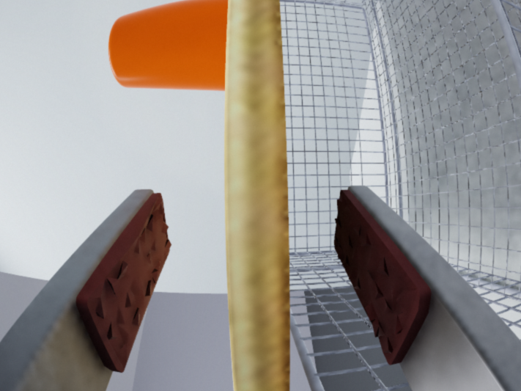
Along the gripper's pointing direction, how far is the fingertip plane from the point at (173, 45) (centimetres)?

The forward distance from the fingertips along the approach axis to the point at (173, 45) is 10.7 centimetres.

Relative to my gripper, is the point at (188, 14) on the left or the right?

Relative to my fingers, the point at (188, 14) is on my left.

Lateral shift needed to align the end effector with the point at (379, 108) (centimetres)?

The left-right offset of the point at (379, 108) with respect to the end effector is 15.4 centimetres to the right.

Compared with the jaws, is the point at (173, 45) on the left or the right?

With respect to the fingers, the point at (173, 45) is located on the left.

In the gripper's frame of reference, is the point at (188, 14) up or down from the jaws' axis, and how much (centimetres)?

Viewed through the wrist-mounted camera, the point at (188, 14) is displaced vertically from the gripper's boresight by 7.7 centimetres up.

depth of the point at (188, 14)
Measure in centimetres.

From the lens, the point at (188, 14) is about 14.6 centimetres away.

